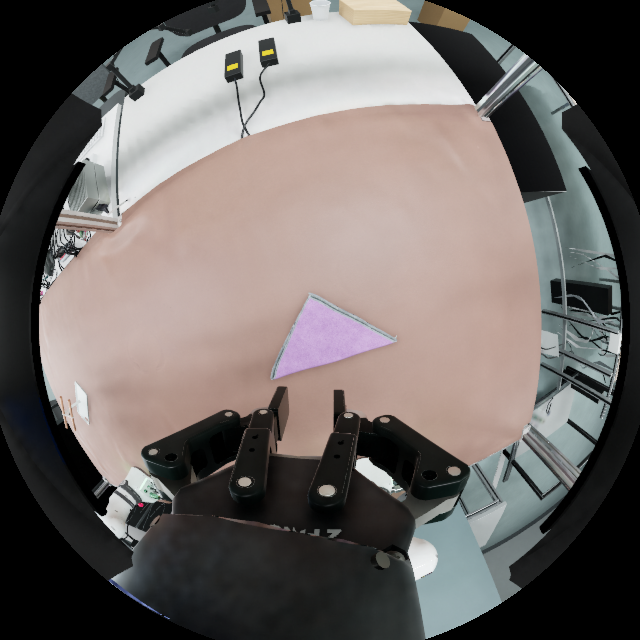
**What is the depth value of the purple towel near (337,337) (millimetres)? Answer in JSON.**
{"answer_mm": 526}

**Measure how far the point at (180,526) and the purple towel near (337,337) are from each other. (in millimetres) Answer in JSON.**
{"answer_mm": 504}

**Which object, the point at (336,239) or the point at (180,526), has more distance to the camera? Answer in JSON.**
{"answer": "point at (336,239)"}

